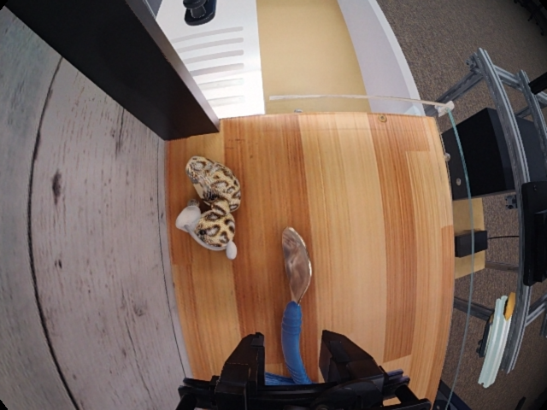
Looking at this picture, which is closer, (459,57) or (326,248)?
(326,248)

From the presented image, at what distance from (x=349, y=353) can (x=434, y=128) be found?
0.655 ft

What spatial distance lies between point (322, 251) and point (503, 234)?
1.148 m

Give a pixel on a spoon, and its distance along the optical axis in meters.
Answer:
(302, 272), 0.144 meters

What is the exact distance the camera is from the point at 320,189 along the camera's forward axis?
0.546 feet

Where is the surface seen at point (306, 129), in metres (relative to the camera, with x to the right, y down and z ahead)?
(0.025, -0.058, 0.170)

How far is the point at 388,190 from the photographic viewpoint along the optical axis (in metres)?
0.166

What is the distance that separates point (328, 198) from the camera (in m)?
0.166

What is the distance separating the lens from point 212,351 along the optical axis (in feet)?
0.509

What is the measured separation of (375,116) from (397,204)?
0.075 m

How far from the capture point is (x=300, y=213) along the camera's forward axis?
6.49 inches

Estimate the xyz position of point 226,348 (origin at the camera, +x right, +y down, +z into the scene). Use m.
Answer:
(-0.037, 0.114, 0.155)

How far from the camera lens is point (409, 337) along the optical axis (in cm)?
15.5

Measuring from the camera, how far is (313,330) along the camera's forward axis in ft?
0.515

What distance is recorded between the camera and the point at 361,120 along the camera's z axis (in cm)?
17.1

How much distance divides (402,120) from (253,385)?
0.214m

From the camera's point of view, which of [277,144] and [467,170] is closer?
[277,144]

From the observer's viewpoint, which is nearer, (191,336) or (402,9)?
(191,336)
